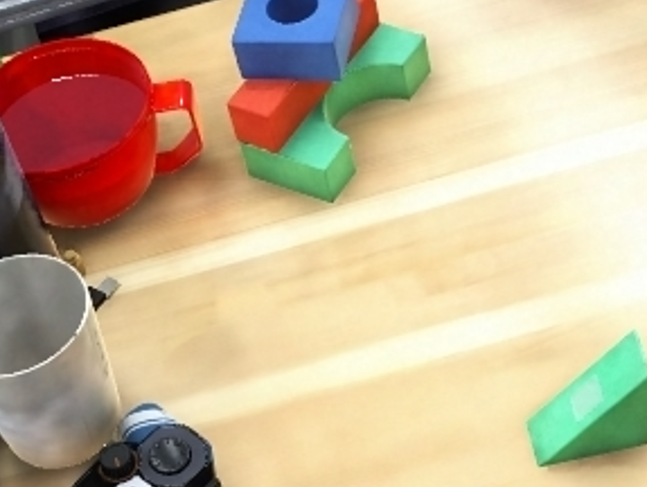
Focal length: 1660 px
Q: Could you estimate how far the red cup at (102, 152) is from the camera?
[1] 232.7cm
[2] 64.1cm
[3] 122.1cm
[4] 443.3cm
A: 3
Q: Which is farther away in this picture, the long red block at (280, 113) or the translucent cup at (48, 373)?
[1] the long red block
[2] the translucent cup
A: 1
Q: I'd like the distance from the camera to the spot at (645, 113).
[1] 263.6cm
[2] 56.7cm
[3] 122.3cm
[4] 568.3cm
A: 3
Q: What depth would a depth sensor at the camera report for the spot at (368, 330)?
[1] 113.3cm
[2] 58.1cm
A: 1
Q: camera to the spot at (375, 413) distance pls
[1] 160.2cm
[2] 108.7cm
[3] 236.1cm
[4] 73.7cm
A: 2
